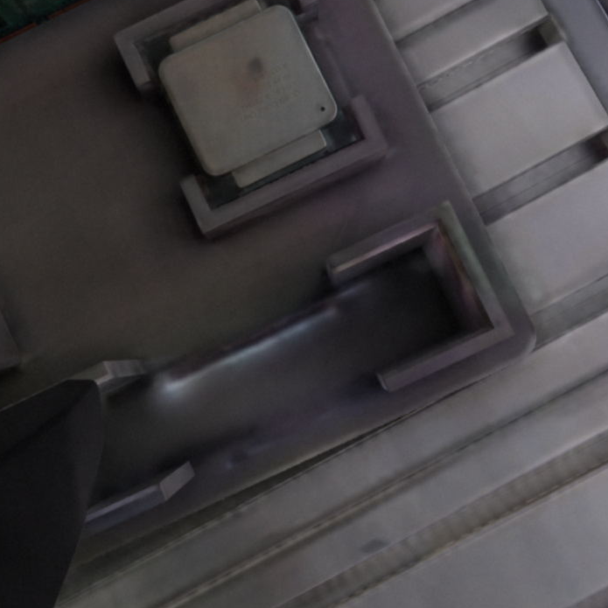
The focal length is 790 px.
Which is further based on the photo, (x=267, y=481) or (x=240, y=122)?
(x=267, y=481)

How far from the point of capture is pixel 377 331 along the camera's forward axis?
0.765 feet

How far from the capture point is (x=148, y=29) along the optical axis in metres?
0.23

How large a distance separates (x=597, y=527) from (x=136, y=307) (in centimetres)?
15.2

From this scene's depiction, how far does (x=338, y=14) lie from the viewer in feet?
0.79

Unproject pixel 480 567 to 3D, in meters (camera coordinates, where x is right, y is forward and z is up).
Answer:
(0.053, 0.236, -0.078)

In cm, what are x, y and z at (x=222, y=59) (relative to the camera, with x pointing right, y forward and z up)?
(-2.3, 22.5, 7.0)

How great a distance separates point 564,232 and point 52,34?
0.17 m

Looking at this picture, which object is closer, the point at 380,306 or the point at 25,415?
the point at 25,415

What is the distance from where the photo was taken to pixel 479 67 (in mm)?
258

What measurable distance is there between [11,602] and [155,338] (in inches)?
6.14

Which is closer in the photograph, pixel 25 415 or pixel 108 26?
pixel 25 415

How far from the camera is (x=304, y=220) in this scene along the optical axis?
236 mm

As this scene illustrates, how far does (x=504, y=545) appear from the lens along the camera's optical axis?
0.24 m

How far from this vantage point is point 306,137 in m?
0.23

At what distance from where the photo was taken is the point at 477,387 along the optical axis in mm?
239

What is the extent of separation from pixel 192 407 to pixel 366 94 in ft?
0.35

